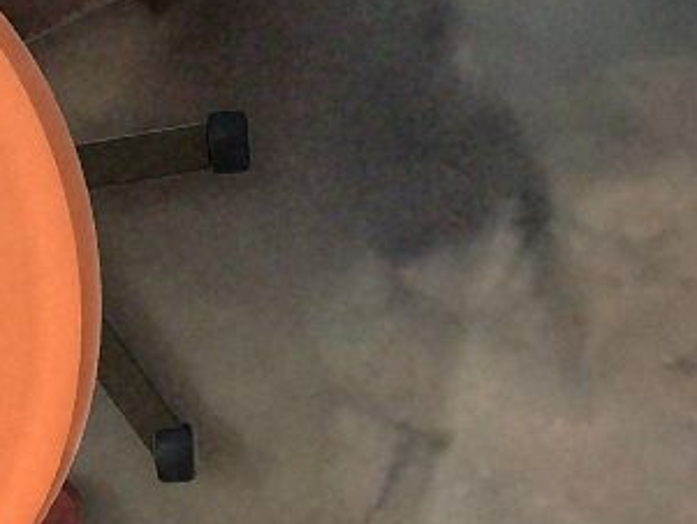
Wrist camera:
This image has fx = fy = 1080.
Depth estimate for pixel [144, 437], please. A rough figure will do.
0.84 m.

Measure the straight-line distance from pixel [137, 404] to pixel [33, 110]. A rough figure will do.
0.49 m.

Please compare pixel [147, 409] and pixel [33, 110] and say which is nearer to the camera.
Pixel [33, 110].

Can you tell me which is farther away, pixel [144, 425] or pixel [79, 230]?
Pixel [144, 425].

